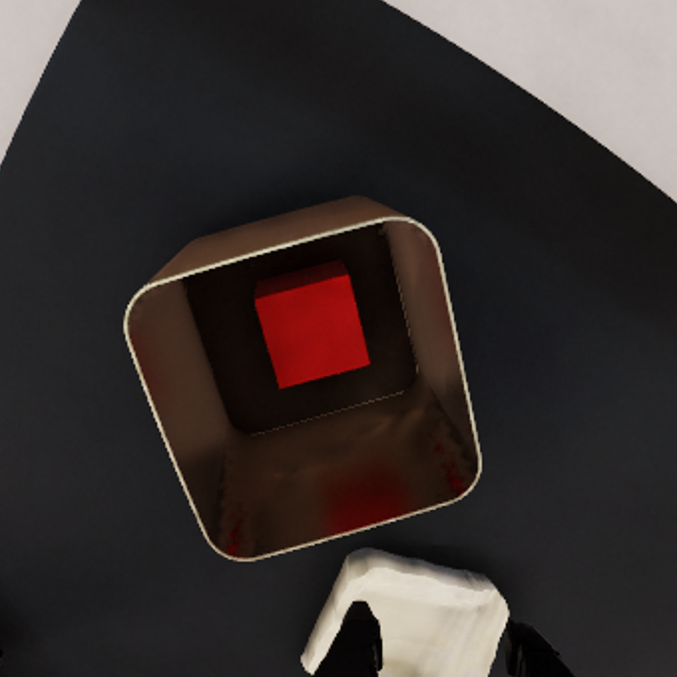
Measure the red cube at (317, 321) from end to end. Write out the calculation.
True size ≈ 2.9 cm
Opposite edges: (265, 335), (358, 311)
Size in the image = sqrt((358 - 265)^2 + (335 - 311)^2) = 96 px
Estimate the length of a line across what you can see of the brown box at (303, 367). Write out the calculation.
True size ≈ 9.3 cm
Opposite edges: (261, 219), (351, 533)
Size in the image = sqrt((351 - 261)^2 + (533 - 219)^2) = 327 px
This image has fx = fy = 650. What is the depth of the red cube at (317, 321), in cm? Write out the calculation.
Depth = focal length * true size / size in the image = 650 * 2.9 / 96 = 19.6 cm
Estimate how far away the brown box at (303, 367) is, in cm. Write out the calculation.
Depth = focal length * true size / size in the image = 650 * 9.3 / 327 = 18.5 cm
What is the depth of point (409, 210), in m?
0.22
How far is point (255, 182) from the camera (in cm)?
20.5
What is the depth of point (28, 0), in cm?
16.7
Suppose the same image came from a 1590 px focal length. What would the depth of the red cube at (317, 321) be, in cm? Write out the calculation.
Depth = focal length * true size / size in the image = 1590 * 2.9 / 96 = 48.0 cm
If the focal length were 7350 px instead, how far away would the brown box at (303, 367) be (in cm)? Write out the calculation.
Depth = focal length * true size / size in the image = 7350 * 9.3 / 327 = 209.0 cm
